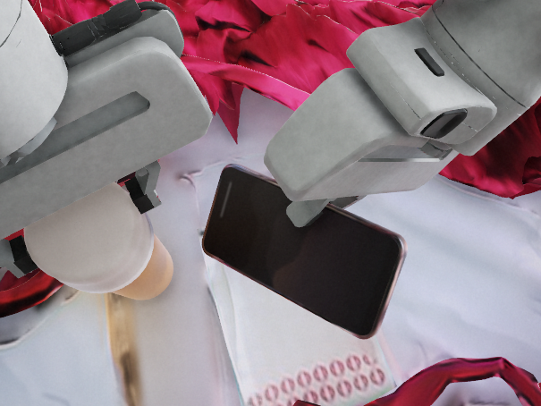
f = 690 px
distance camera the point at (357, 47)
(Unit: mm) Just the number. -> 380
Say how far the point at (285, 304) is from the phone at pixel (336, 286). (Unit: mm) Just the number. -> 125
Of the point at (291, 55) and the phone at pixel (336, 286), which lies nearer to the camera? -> phone at pixel (336, 286)
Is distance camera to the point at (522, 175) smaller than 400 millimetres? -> no
